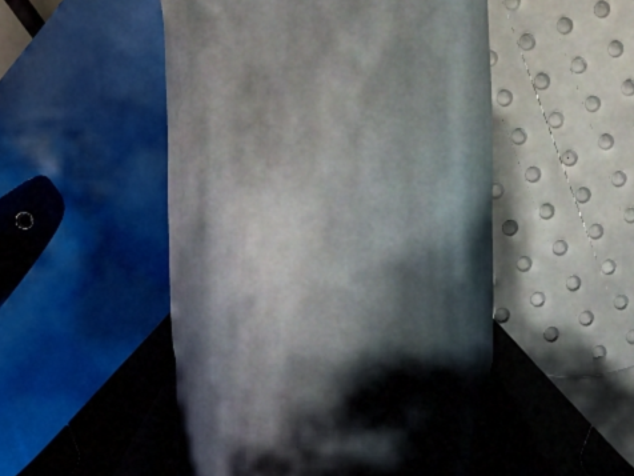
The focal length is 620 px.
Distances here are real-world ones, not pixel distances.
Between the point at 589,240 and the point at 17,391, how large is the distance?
23.5 cm

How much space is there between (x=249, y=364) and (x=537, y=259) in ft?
0.60

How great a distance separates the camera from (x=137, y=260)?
24.1 cm

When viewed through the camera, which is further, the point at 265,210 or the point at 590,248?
the point at 590,248

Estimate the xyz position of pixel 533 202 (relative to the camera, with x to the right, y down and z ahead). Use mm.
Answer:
(86, -14, 246)

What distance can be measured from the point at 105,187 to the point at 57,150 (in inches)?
0.85

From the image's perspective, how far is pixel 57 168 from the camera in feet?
0.76

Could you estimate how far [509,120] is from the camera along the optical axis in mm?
242

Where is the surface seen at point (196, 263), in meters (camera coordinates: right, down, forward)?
(-0.019, 0.004, 0.098)

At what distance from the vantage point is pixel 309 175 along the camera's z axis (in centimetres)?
9.0

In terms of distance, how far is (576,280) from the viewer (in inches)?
9.97

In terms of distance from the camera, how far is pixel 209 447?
0.329 ft

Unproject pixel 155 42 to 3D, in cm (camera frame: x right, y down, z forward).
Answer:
(-6.0, -7.2, 23.2)

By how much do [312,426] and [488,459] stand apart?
3.3 centimetres

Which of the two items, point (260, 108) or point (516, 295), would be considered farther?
point (516, 295)

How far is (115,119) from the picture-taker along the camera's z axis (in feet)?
0.77

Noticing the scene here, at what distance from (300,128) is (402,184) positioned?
0.02 metres

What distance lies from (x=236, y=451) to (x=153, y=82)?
0.17m

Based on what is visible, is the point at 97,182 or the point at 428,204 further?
the point at 97,182

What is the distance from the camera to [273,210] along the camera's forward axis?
0.09 meters

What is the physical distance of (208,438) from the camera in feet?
0.33
